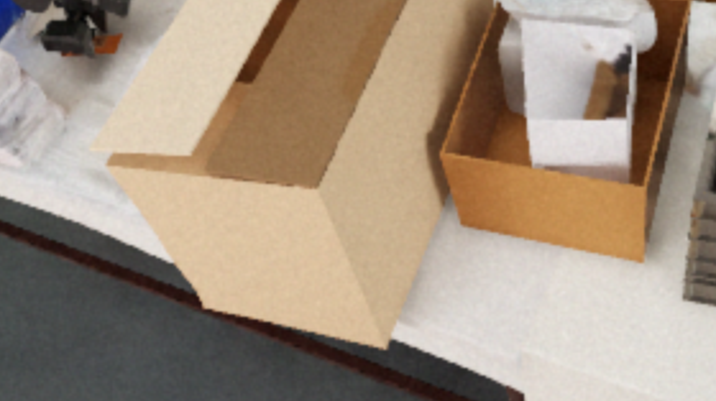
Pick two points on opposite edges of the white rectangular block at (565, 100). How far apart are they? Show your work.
Physical span ≈ 11.5 cm
Endpoints: (524, 98), (634, 104)
Span in pixels = √((634 - 524)² + (104 - 98)²) = 110 px
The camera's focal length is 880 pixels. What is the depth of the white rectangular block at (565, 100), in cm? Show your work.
Depth = focal length × physical span / span in pixels = 880 × 11.5 / 110 = 92.0 cm
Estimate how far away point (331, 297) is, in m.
0.958
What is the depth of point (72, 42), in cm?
127.0
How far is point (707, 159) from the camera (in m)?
0.867
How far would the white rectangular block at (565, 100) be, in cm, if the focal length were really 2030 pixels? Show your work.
Depth = focal length × physical span / span in pixels = 2030 × 11.5 / 110 = 212.2 cm
